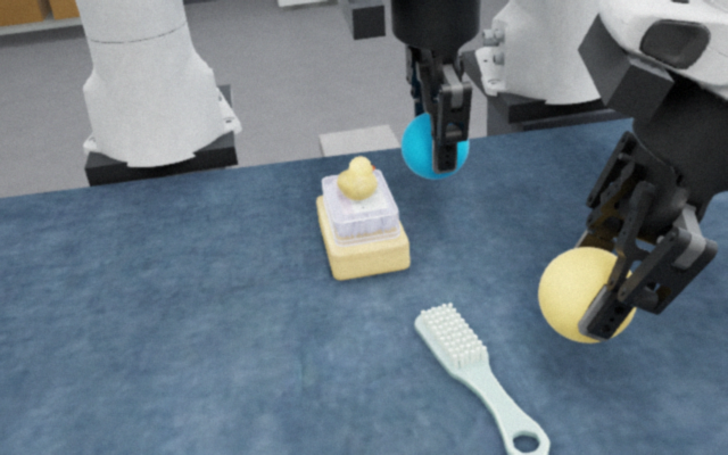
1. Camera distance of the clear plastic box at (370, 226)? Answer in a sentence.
The range from the camera to the clear plastic box at (370, 226) is 65.9 centimetres.
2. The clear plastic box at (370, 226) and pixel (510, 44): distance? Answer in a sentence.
distance from the clear plastic box at (370, 226) to pixel (510, 44) is roughly 37.9 centimetres
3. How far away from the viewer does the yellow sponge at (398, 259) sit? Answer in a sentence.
Relative to the camera, the yellow sponge at (398, 259) sits at a depth of 66.8 centimetres.
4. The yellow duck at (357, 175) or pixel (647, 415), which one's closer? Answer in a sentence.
Measured from the camera, the closer of pixel (647, 415) and the yellow duck at (357, 175) is pixel (647, 415).
